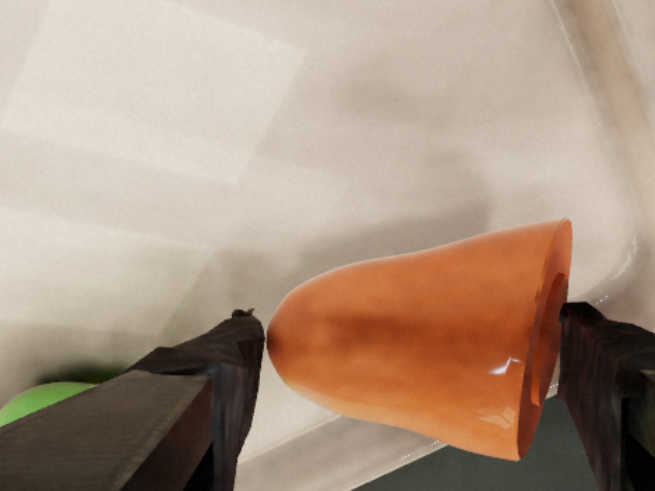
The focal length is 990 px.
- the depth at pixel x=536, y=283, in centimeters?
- Maybe 12.5 centimeters.
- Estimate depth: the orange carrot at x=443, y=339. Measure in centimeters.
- Its depth is about 12.7 centimeters.
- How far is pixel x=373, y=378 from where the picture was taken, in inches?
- It's about 5.2 inches away.
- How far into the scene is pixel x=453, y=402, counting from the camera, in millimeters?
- Its depth is about 128 millimeters.
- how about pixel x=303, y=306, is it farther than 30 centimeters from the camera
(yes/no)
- No
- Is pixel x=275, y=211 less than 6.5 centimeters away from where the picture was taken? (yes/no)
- No
